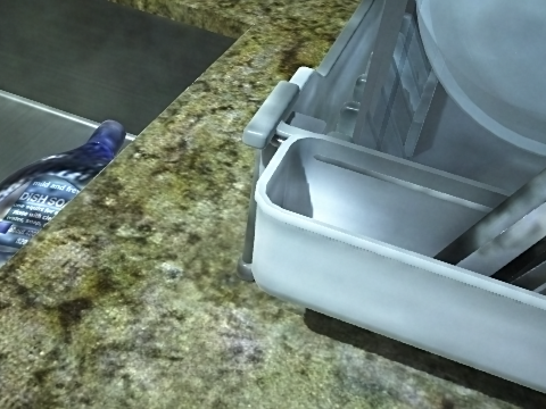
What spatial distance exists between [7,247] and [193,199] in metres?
0.166

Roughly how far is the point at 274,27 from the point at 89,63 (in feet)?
0.629

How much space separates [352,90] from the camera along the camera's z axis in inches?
16.23

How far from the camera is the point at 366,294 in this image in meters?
0.232

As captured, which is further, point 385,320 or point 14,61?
point 14,61

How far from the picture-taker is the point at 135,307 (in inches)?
11.93

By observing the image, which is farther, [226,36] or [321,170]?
[226,36]

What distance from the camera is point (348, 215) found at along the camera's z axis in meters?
0.272

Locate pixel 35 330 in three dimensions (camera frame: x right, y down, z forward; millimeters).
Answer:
(-102, 54, 287)

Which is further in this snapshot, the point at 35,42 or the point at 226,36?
the point at 35,42

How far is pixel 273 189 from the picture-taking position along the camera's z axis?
0.244 metres

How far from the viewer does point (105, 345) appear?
0.936 ft

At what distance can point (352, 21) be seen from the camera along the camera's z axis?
0.392 metres

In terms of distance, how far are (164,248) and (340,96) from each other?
0.134m

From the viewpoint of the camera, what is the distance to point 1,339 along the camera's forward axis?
0.281 m

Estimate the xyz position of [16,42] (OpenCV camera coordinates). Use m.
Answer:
(-0.245, -0.155, 0.637)

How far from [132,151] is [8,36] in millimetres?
327
